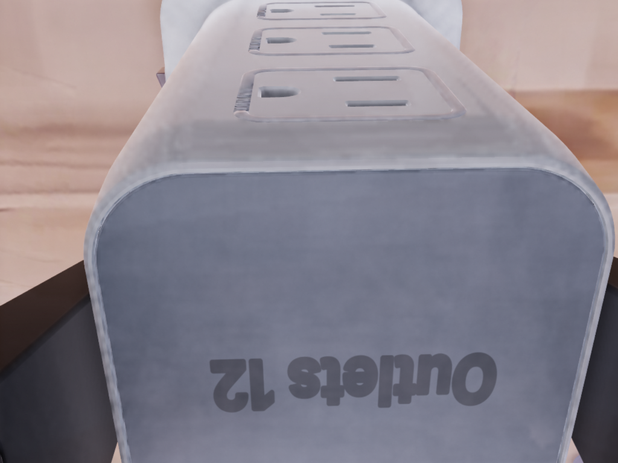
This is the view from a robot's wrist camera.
Of point 312,43 and point 168,199, the camera is farther from point 312,43.
Point 417,434 and point 98,110 are 8.3 in apart.
Point 9,196 lies at a distance from point 168,199 of about 9.1 in.
From the viewpoint of this photo, point 296,21 is 5.4 in away.
The estimated depth of point 236,154 from the camera is 2.7 in.
Between point 98,110 and point 417,434, the object deeper in the scene is point 98,110.
